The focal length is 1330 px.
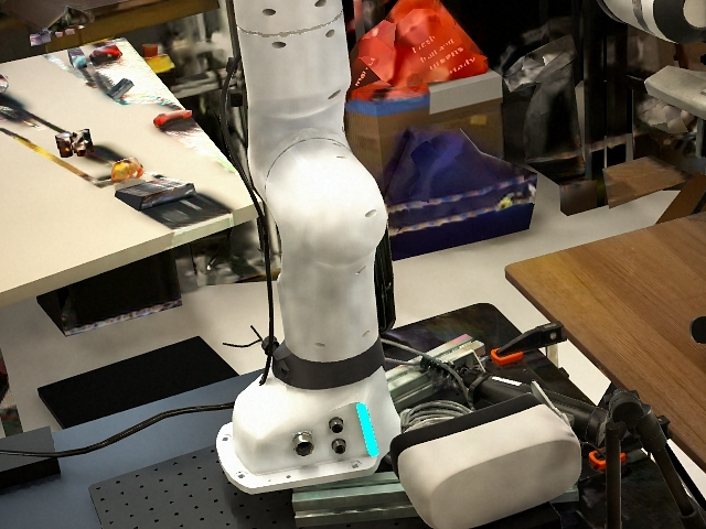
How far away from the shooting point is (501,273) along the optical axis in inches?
139.04

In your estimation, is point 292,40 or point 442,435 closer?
point 292,40

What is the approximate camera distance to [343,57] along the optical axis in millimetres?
1362

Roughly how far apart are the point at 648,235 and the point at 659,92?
2.124ft

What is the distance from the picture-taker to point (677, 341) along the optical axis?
6.064 ft

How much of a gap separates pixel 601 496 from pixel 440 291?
1933 millimetres

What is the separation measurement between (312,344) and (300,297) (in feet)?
0.209

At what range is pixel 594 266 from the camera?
2.063 metres

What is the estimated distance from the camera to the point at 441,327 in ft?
6.355

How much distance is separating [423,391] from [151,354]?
166.9cm

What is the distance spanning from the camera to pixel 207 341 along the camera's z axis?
3388 millimetres

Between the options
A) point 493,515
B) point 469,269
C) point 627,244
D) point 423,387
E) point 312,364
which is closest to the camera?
point 493,515

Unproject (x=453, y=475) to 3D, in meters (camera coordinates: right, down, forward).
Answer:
(0.104, 0.219, 1.374)

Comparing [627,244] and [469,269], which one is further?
[469,269]

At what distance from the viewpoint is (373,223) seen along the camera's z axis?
1357mm

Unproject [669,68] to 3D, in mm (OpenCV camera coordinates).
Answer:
(366, -226, 1532)

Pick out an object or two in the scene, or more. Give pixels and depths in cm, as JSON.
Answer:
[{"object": "headset", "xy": [491, 467], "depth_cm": 138.7}]

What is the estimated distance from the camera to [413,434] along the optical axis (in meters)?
1.440
